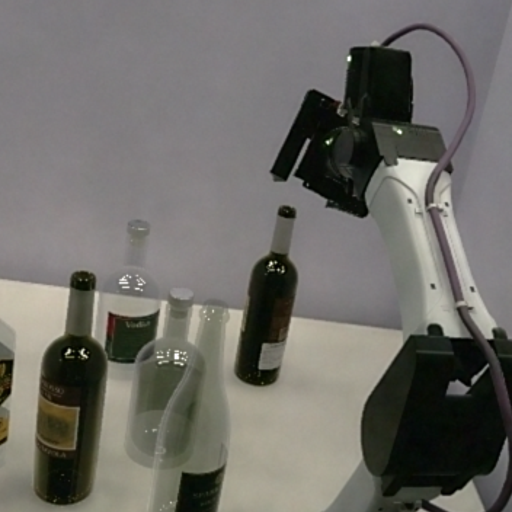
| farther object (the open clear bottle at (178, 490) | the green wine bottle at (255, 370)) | green wine bottle |
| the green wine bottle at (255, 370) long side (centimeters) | 29.1 |
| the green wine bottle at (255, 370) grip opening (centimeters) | 7.4 |
